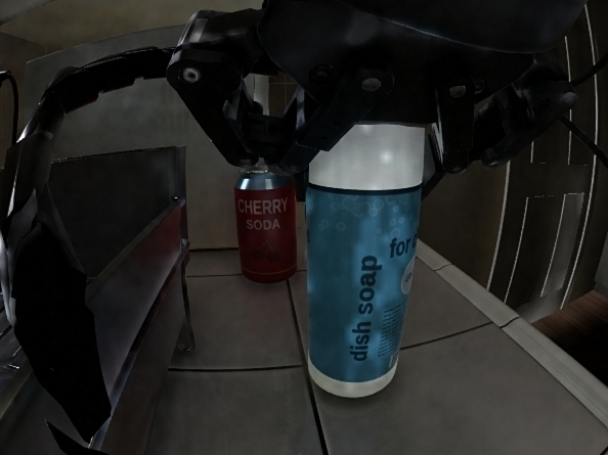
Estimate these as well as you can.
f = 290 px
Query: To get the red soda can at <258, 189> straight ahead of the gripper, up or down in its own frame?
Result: Up.
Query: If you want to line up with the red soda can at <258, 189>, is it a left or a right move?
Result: left
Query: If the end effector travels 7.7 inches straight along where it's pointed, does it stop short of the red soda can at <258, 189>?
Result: No.
